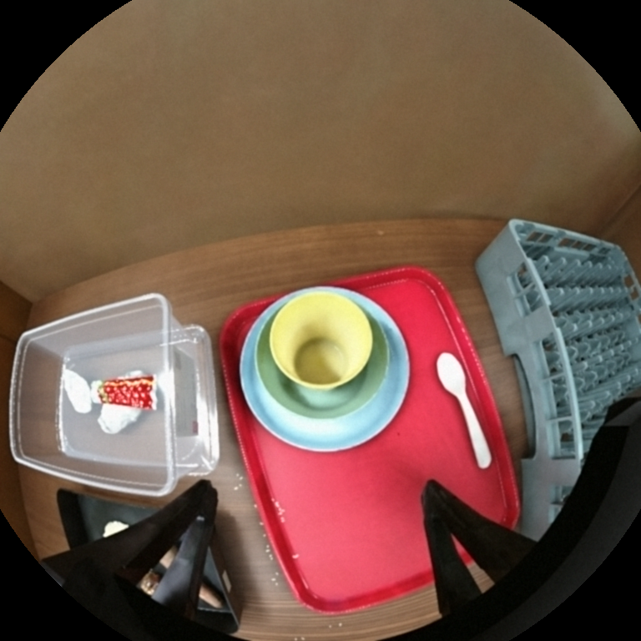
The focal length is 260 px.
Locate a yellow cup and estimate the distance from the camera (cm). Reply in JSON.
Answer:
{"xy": [304, 330], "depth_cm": 24.4}

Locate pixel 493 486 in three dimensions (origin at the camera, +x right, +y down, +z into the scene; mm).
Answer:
(222, 212, 227)

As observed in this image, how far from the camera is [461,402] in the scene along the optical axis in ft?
0.86

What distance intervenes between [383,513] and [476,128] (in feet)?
1.60

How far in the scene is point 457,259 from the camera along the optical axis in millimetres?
364

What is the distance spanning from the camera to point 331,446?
0.24 m

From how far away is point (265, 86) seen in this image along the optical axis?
17.2 centimetres

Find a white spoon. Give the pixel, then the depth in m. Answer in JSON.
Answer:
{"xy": [445, 368], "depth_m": 0.286}

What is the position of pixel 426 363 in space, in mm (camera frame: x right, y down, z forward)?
(130, 53, 293)

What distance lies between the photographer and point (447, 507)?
2.63 inches

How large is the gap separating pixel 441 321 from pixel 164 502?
436 mm

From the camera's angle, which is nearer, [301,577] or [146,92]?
[146,92]

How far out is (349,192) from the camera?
328 millimetres

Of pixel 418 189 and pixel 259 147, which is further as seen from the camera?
pixel 418 189

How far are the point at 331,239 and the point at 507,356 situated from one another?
317 mm

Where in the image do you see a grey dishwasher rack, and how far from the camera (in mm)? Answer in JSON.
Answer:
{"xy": [505, 283], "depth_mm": 291}

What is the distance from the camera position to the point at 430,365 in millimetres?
292

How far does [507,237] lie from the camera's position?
27.3 cm

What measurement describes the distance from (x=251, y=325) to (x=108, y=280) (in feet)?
1.01

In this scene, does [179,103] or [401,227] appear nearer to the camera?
[179,103]
